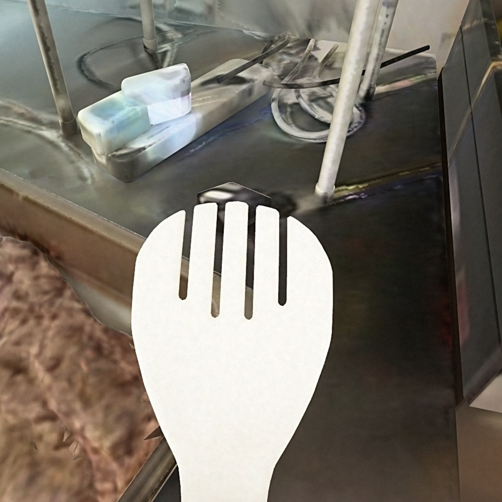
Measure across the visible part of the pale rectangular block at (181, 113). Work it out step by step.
True span ≈ 7.9 cm
Edges: (154, 70), (197, 137)
Span in pixels = √((197 - 154)² + (137 - 70)²) = 80 px
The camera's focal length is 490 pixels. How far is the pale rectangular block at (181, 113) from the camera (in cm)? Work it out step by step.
Depth = focal length · true span / span in pixels = 490 · 7.9 / 80 = 48.4 cm
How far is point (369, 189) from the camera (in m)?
0.491
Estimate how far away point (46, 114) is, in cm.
55.8
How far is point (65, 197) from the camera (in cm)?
47.7
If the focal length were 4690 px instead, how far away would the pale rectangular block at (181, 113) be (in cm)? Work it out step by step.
Depth = focal length · true span / span in pixels = 4690 · 7.9 / 80 = 463.1 cm
